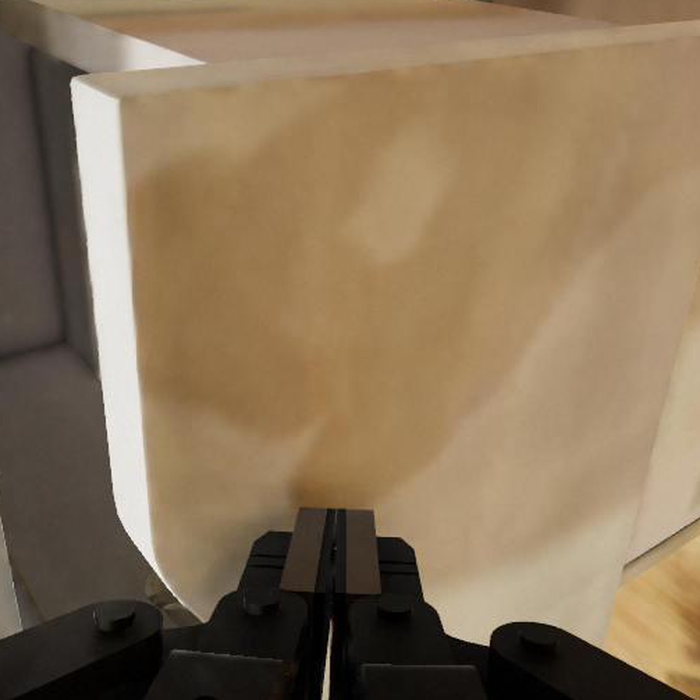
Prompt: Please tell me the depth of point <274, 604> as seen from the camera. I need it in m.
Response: Close to 0.111 m.

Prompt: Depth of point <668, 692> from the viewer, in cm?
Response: Approximately 9.8 cm.

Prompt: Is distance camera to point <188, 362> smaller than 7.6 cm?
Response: No

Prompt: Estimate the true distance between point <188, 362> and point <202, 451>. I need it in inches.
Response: Best guess: 0.7 in.

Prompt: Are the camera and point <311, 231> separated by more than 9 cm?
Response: Yes

